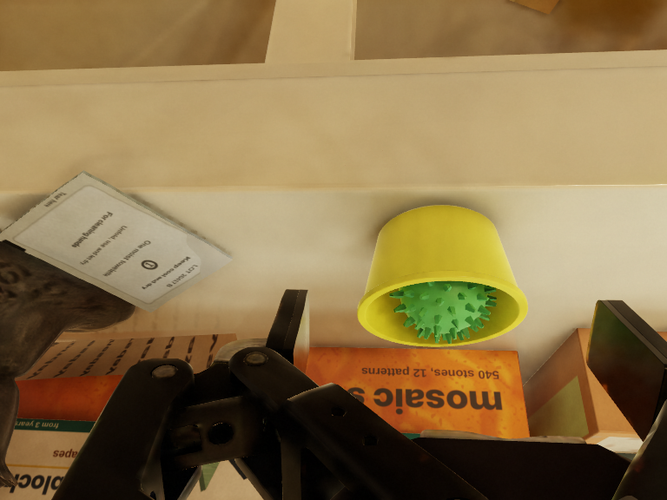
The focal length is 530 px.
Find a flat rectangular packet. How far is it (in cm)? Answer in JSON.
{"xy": [69, 230], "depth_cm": 20.8}
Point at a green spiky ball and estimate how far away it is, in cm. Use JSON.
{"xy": [441, 318], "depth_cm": 18.7}
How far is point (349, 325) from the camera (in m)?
0.29
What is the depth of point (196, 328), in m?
0.30
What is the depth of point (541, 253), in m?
0.22
